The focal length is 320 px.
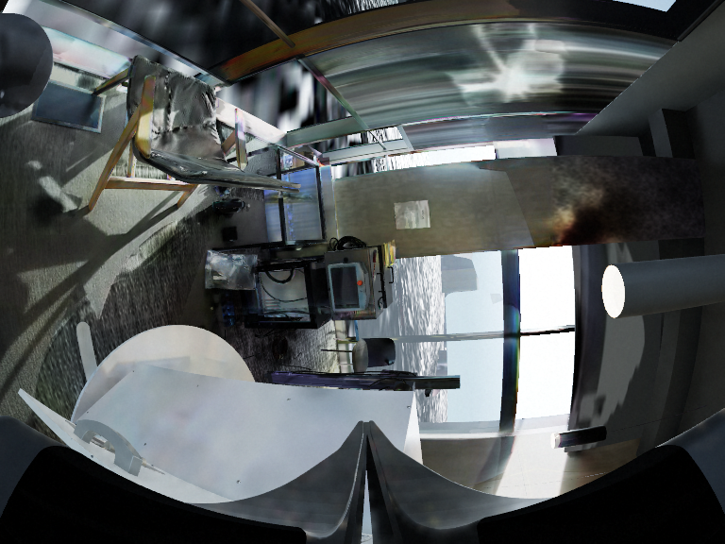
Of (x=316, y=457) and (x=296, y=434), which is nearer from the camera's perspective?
(x=316, y=457)

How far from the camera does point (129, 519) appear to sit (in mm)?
18

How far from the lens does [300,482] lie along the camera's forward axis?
1.94 inches

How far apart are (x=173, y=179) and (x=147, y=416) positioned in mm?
1482

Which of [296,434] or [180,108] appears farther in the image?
[180,108]

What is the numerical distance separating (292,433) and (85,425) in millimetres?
321

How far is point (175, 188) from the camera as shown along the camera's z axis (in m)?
1.61

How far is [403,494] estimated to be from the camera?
0.04 meters

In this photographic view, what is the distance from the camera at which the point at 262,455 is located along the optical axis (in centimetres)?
42.1

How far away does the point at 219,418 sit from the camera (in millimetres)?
510

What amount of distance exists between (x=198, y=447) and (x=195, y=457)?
0.03 meters

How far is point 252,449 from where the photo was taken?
0.44 meters

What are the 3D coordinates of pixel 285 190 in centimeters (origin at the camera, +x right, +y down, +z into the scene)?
(-33.8, -35.9, 134.0)

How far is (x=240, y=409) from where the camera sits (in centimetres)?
53.1

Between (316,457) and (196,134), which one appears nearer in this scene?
(316,457)

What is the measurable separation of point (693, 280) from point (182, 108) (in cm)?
217.5

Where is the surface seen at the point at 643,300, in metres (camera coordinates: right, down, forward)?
(0.698, 0.072, 0.573)
